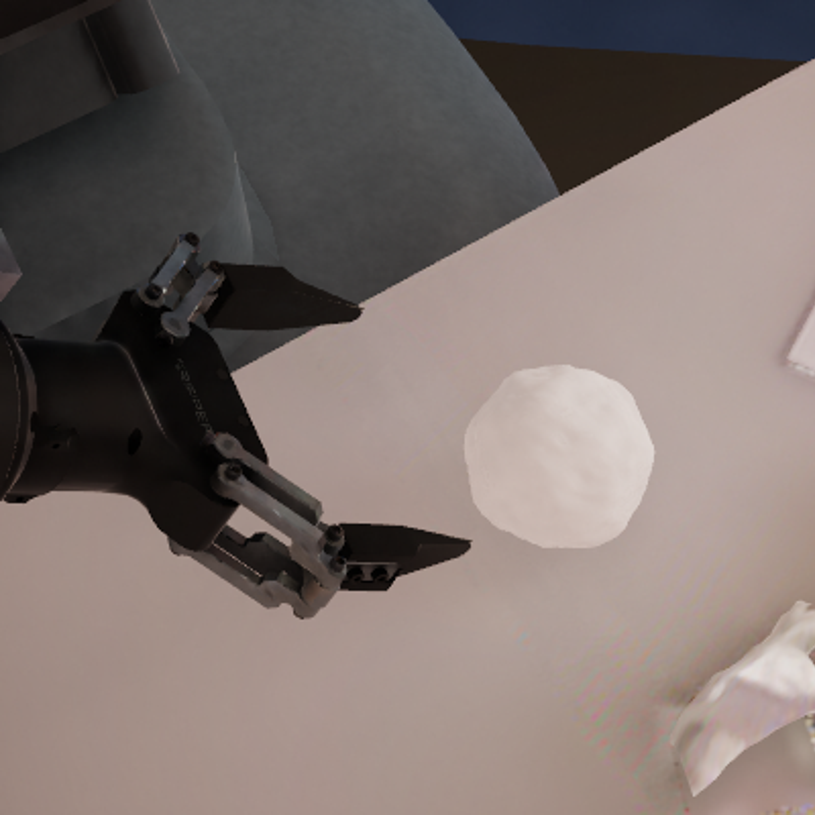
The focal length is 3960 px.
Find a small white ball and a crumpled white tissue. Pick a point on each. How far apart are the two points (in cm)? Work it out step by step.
Small white ball: at (565, 451), depth ≈ 140.9 cm
Crumpled white tissue: at (773, 679), depth ≈ 141.2 cm
Difference across the image ≈ 11.0 cm
Depth difference = 141.2 − 140.9 = 0.3 cm
Straight-line distance = √(difference across the image² + depth difference²) = √(11.0² + 0.3²) = 11.0 cm
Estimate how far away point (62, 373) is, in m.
1.26
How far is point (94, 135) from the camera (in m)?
1.69
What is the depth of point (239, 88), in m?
1.80
